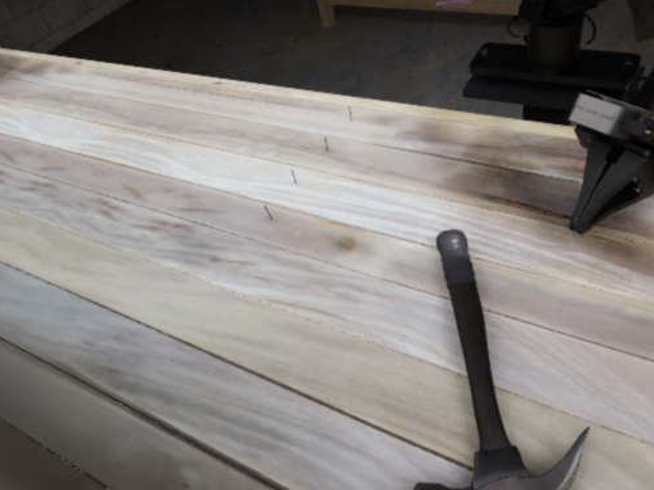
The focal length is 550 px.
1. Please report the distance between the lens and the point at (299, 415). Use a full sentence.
The camera is separated from the point at (299, 415) by 17.7 inches.
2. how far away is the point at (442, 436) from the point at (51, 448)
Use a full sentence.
The estimated distance from the point at (442, 436) to the point at (51, 448) is 12.9 inches.
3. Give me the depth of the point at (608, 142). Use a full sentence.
From the viewpoint of this photo, the point at (608, 142) is 18.7 inches away.
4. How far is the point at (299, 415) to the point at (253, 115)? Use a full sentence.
A string stretched from the point at (299, 415) to the point at (253, 115) would measure 19.1 inches.
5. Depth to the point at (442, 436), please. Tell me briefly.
The depth of the point at (442, 436) is 16.3 inches.
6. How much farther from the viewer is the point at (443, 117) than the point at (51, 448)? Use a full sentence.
Along the optical axis, the point at (443, 117) is offset behind the point at (51, 448) by 9.4 inches.
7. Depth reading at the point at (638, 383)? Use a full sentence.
The camera sees the point at (638, 383) at a depth of 16.3 inches.
